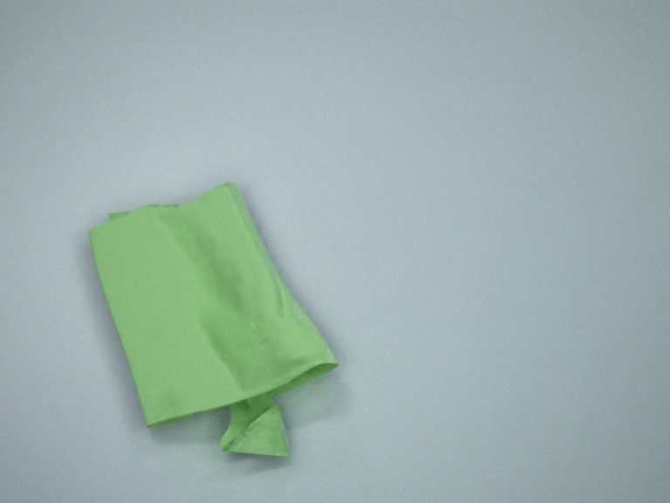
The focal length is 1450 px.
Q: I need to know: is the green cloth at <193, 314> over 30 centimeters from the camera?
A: yes
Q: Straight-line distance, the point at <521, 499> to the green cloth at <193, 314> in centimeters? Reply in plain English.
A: My estimate is 15.0 centimeters.
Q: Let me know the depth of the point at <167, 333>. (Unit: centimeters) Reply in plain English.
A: Roughly 58.4 centimeters from the viewpoint.
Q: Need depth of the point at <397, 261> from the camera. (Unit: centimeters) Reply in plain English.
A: Close to 62.1 centimeters.
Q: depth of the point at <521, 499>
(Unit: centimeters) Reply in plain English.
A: It's roughly 57.3 centimeters from the lens.
